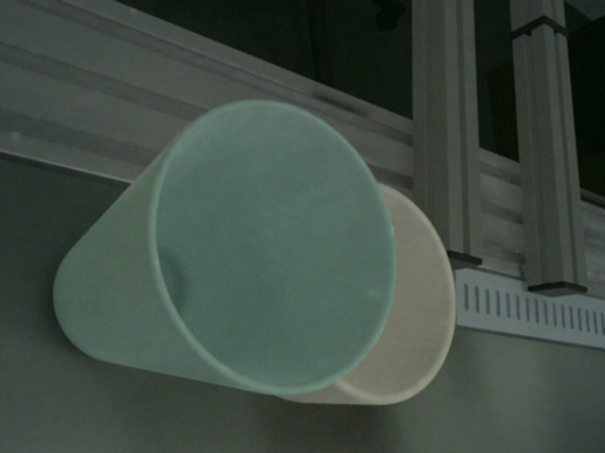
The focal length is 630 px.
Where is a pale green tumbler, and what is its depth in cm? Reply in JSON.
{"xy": [262, 215], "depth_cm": 23.8}
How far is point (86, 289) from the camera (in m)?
0.21
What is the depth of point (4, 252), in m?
0.25
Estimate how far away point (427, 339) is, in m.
0.31
